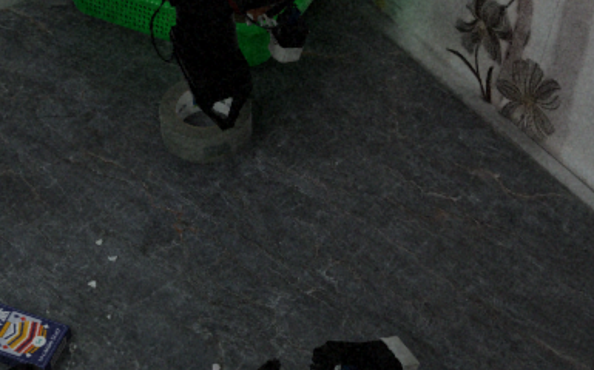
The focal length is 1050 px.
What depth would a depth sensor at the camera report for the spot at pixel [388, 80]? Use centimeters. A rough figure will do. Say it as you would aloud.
One hundred forty-one centimetres
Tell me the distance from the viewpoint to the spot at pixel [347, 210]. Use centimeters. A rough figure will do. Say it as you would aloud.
One hundred twenty-six centimetres
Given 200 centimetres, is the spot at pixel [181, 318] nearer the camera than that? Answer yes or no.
Yes
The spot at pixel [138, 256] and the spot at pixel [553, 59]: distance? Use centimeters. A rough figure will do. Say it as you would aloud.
Fifty-five centimetres
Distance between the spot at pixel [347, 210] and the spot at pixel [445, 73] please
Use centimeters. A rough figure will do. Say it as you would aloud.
Thirty centimetres
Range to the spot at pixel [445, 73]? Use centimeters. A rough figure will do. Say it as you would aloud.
One hundred forty-four centimetres
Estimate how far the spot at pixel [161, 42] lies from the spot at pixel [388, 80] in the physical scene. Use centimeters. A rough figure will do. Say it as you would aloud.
Thirty-two centimetres
